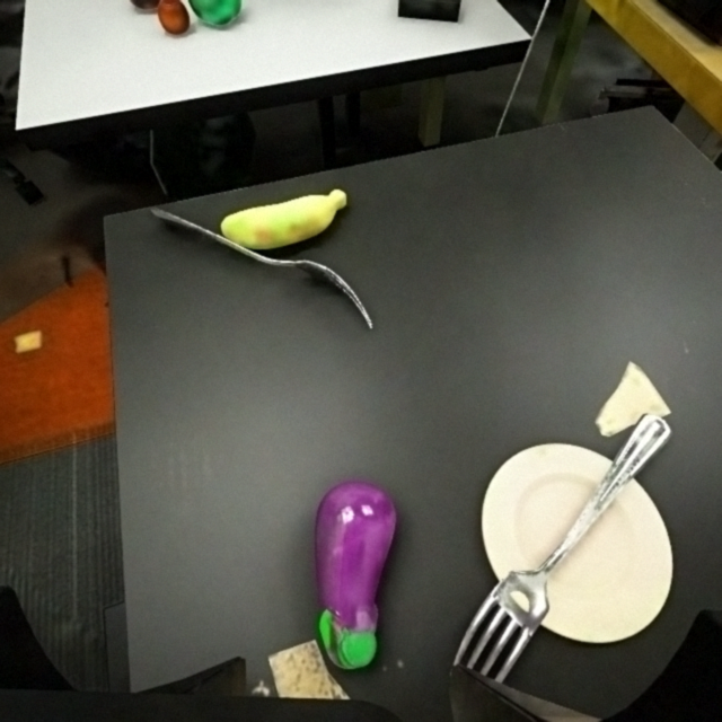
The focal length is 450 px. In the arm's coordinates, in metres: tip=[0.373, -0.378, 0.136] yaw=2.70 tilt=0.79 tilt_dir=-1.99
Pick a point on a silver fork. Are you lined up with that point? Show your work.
Silver fork: pixel (643, 443)
Going straight down, the gripper lands at: (351, 655)
Offset right in the picture ~ 0.162 m
Offset up in the picture ~ 0.104 m
Picture right, in the arm's axes = (cos(yaw), sin(yaw)) = (cos(2.70), sin(2.70)) = (-0.904, 0.427)
Picture up, in the arm's axes = (-sin(yaw), cos(yaw)) = (-0.427, -0.904)
Move = offset right * picture right + offset up * picture up = 0.162 * (-0.904, 0.427) + 0.104 * (-0.427, -0.904) = (-0.191, -0.025) m
Target = tip + move = (0.373, -0.378) + (-0.191, -0.025) = (0.182, -0.403) m
Distance to move = sqrt((-0.191)**2 + (-0.025)**2) = 0.193 m
Lined up (within 0.02 m)? 0.193 >= 0.02, so no
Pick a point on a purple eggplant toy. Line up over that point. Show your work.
Purple eggplant toy: pixel (352, 586)
Going straight down, the gripper lands at: (351, 655)
Offset right in the picture ~ 0.000 m
Offset up in the picture ~ 0.026 m
Picture right, in the arm's axes = (cos(yaw), sin(yaw)) = (cos(2.70), sin(2.70)) = (-0.904, 0.427)
Picture up, in the arm's axes = (-sin(yaw), cos(yaw)) = (-0.427, -0.904)
Move = offset right * picture right + offset up * picture up = 0.000 * (-0.904, 0.427) + 0.026 * (-0.427, -0.904) = (-0.011, -0.024) m
Target = tip + move = (0.373, -0.378) + (-0.011, -0.024) = (0.362, -0.402) m
Distance to move = sqrt((-0.011)**2 + (-0.024)**2) = 0.026 m
Already lined up (within 0.02 m)? 0.026 >= 0.02, so no
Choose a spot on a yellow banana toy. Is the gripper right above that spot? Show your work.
Yellow banana toy: pixel (241, 230)
Going straight down, the gripper lands at: (351, 655)
Offset right in the picture ~ -0.086 m
Offset up in the picture ~ 0.247 m
Picture right, in the arm's axes = (cos(yaw), sin(yaw)) = (cos(2.70), sin(2.70)) = (-0.904, 0.427)
Picture up, in the arm's axes = (-sin(yaw), cos(yaw)) = (-0.427, -0.904)
Move = offset right * picture right + offset up * picture up = -0.086 * (-0.904, 0.427) + 0.247 * (-0.427, -0.904) = (-0.028, -0.260) m
Target = tip + move = (0.373, -0.378) + (-0.028, -0.260) = (0.345, -0.638) m
Distance to move = sqrt((-0.028)**2 + (-0.260)**2) = 0.262 m
Lined up (within 0.02 m)? 0.262 >= 0.02, so no
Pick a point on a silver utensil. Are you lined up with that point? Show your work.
Silver utensil: pixel (318, 273)
Going straight down, the gripper lands at: (351, 655)
Offset right in the picture ~ -0.031 m
Offset up in the picture ~ 0.221 m
Picture right, in the arm's axes = (cos(yaw), sin(yaw)) = (cos(2.70), sin(2.70)) = (-0.904, 0.427)
Picture up, in the arm's axes = (-sin(yaw), cos(yaw)) = (-0.427, -0.904)
Move = offset right * picture right + offset up * picture up = -0.031 * (-0.904, 0.427) + 0.221 * (-0.427, -0.904) = (-0.066, -0.213) m
Target = tip + move = (0.373, -0.378) + (-0.066, -0.213) = (0.307, -0.591) m
Distance to move = sqrt((-0.066)**2 + (-0.213)**2) = 0.223 m
Lined up (within 0.02 m)? 0.223 >= 0.02, so no
